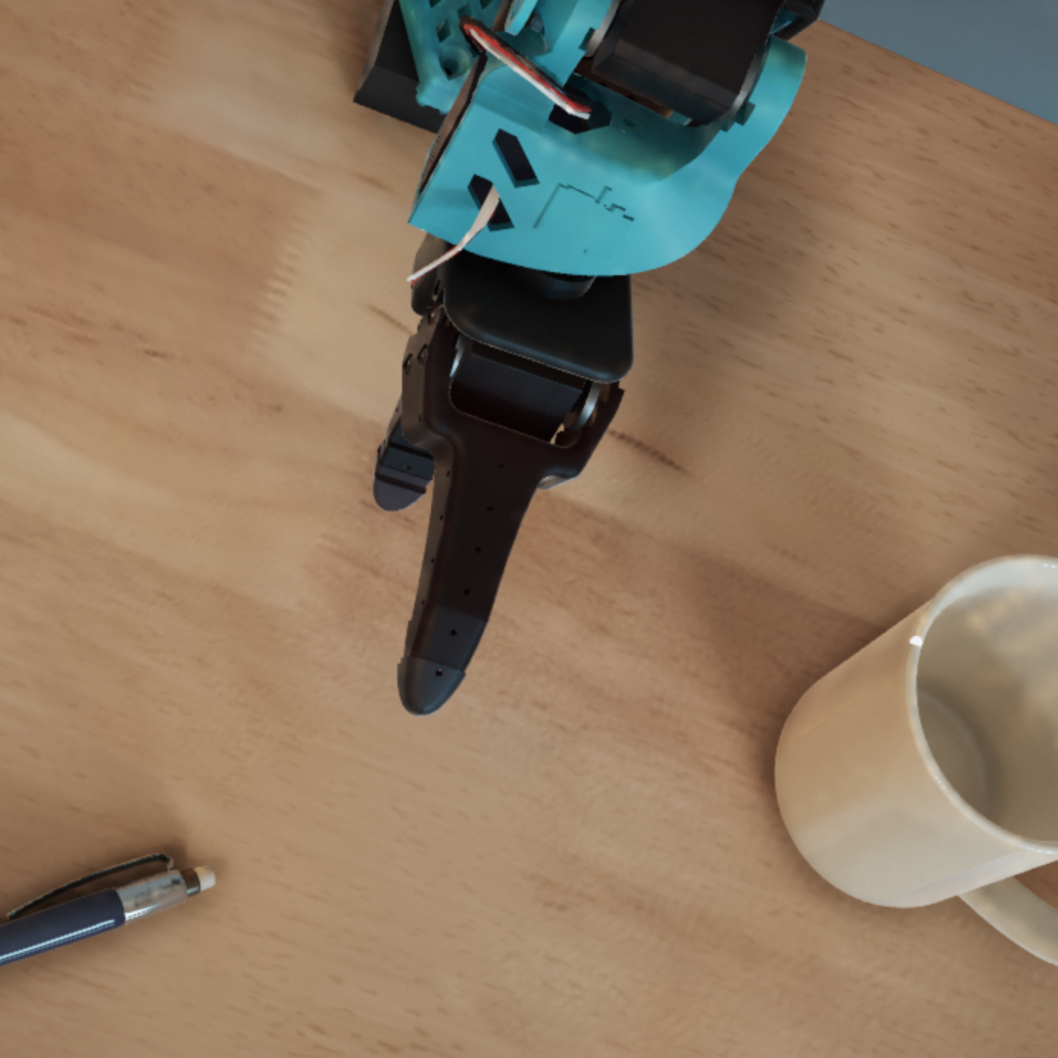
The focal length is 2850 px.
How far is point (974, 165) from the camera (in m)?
0.889
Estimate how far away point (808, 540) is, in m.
0.830
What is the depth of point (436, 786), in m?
0.772
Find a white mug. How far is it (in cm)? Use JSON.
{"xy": [918, 723], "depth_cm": 71.0}
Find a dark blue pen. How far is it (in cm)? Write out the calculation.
Location: (75, 915)
Opposite edges: (47, 893), (66, 946)
Size in pixels = √((66 - 47)² + (946 - 893)²) = 56 px
Physical size ≈ 1.5 cm
Depth = focal length × physical size / size in pixels = 2850 × 1.5 / 56 = 76.3 cm
